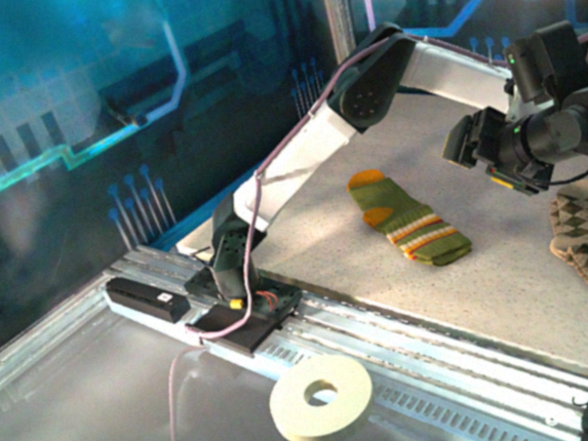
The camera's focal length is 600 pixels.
Prompt: Estimate the true distance between the argyle sock at (584, 216) and the tape roll at (348, 405). Give it in cm.
Response: Just about 47.6 centimeters.

Prompt: Range to the green striped sock at (465, 251) in cm?
Response: Approximately 89.1 centimeters.

Prompt: I need to know which is nearer the camera, pixel (179, 296) or the tape roll at (348, 405).
Response: The tape roll at (348, 405), by the look of it.

Prompt: Between pixel (546, 381) and the argyle sock at (584, 216), what's closest to the camera?
Response: Looks like pixel (546, 381).

Prompt: Depth check: which is nearer the camera, pixel (423, 317) or pixel (421, 134)?
Response: It looks like pixel (423, 317) is nearer.

Prompt: Pixel (459, 297) vs pixel (241, 76), which is nearer the lens?
Response: Should be pixel (459, 297).

Prompt: Quick sanity check: pixel (368, 116) more than 50 centimeters out from the camera? (yes/no)
Response: Yes

Prompt: What is the true 3D distance from pixel (423, 317) to the green striped sock at (465, 251) in cm?
Response: Looks like 14.1 centimeters.

